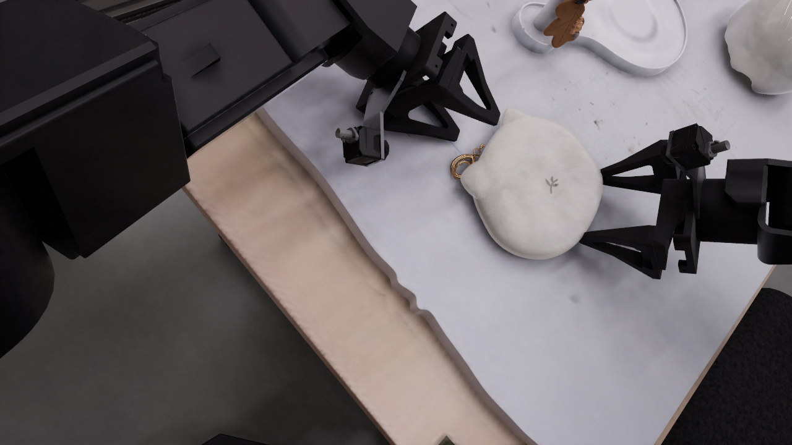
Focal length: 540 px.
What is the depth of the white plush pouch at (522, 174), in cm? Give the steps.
Real size ≈ 12.7 cm
Opposite edges: (489, 140), (582, 236)
Apparent size = √((582 - 489)² + (236 - 140)²) = 134 px
Distance from the camera = focal length · real size / apparent size = 540 · 12.7 / 134 = 51.2 cm
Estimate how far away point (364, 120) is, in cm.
45.2
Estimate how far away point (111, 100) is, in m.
0.248
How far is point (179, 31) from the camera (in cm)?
31.8
